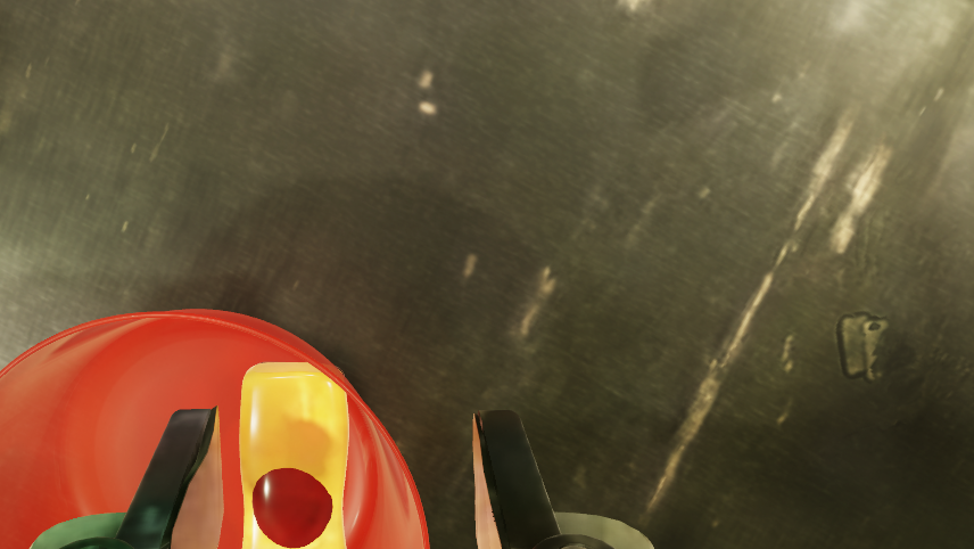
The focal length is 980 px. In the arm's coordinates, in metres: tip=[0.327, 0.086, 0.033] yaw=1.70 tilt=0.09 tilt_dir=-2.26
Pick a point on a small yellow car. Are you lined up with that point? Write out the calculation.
Small yellow car: pixel (306, 477)
Spot straight below the gripper: (390, 279)
Gap right in the image ≈ -0.022 m
Gap up in the image ≈ -0.050 m
Image right, in the arm's axes = (cos(yaw), sin(yaw)) = (cos(1.70), sin(1.70)) = (-0.129, 0.992)
Image up, in the arm's axes = (-sin(yaw), cos(yaw)) = (-0.992, -0.129)
Move = gap right × image right + gap up × image up = -0.022 × (-0.129, 0.992) + (-0.050) × (-0.992, -0.129) = (0.052, -0.015) m
New position = tip + move = (0.327, 0.086) + (0.052, -0.015) = (0.379, 0.071) m
Distance to move = √(0.052² + (-0.015)²) = 0.054 m
Lined up (within 0.02 m)? 0.054 ≥ 0.02, so no
